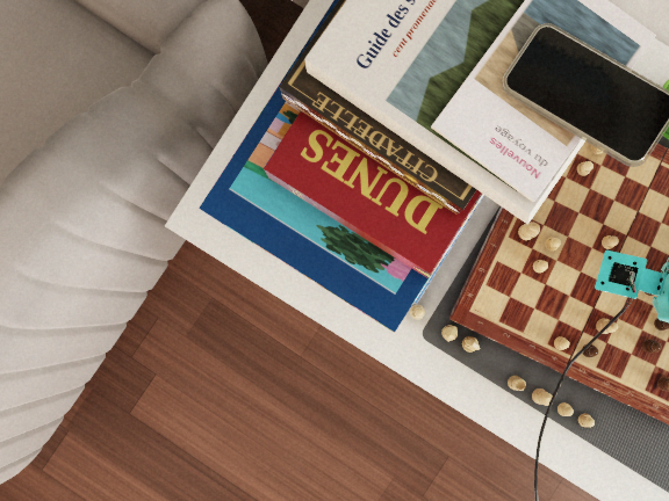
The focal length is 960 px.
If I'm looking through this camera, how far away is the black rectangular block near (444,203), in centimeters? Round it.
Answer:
90cm
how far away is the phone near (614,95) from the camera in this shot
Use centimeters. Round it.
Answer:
79cm
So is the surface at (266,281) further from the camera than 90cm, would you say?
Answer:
yes
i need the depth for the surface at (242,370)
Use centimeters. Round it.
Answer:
187cm
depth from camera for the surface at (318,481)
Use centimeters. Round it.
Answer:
185cm
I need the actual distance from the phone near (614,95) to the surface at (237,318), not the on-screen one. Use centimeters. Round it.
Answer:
119cm
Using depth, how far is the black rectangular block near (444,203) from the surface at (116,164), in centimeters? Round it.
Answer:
42cm
